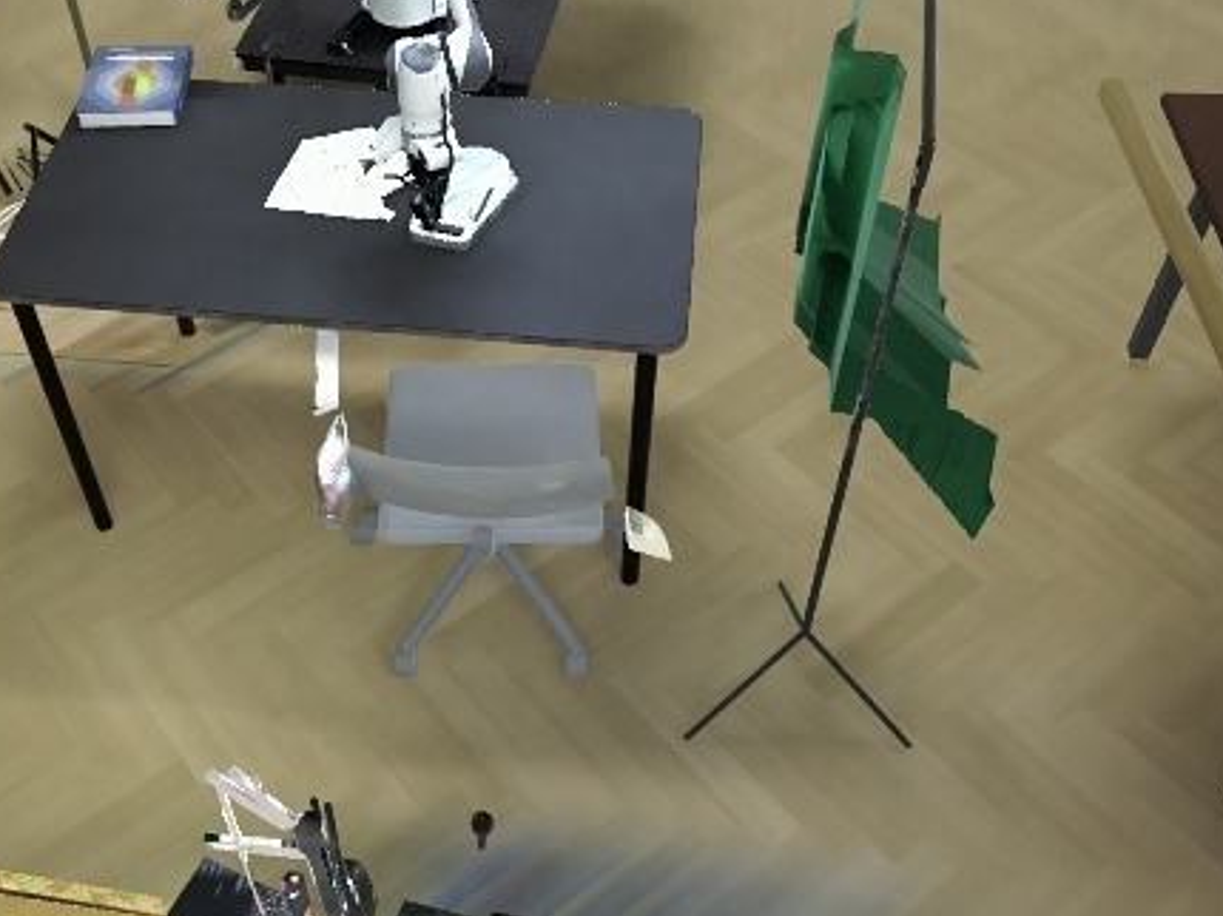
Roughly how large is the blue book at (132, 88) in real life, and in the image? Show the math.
True span ≈ 22.1 cm
Opposite edges: (82, 88), (187, 88)
Apparent span = 187 − 82 = 105 px
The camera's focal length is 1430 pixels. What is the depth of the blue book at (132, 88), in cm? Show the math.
Distance = focal length × true span ÷ apparent span = 1430 × 22.1 ÷ 105 = 301.0 cm
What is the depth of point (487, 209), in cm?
270.4
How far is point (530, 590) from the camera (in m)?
2.909
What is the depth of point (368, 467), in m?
2.367
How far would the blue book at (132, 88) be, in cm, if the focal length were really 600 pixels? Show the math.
Distance = focal length × true span ÷ apparent span = 600 × 22.1 ÷ 105 = 126.3 cm
